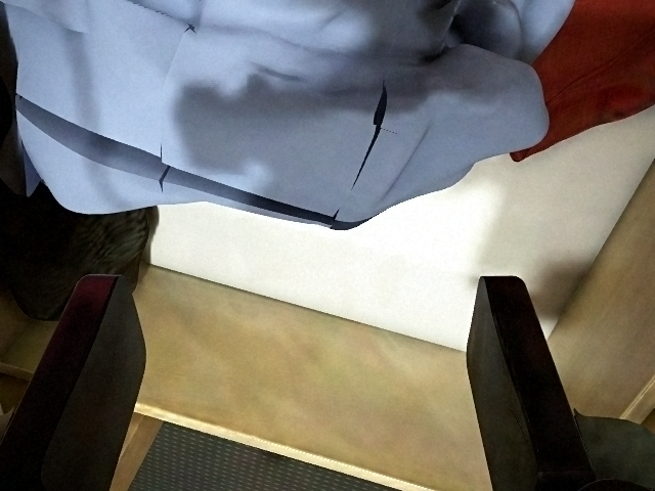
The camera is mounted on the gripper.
The depth of the spot at (271,308) is 0.540 m.
From where the picture was taken, the spot at (447,488) is about 0.435 m away.
From the lens, the spot at (565,476) is about 0.072 m away.
The scene depth at the spot at (527,301) is 0.094 m.
The camera sees the spot at (567,0) at a depth of 0.245 m.
The distance separating the spot at (486,327) and the spot at (447,488) is roughly 0.380 m.
The distance from the camera to the spot at (486,327) comes out to 0.096 m.
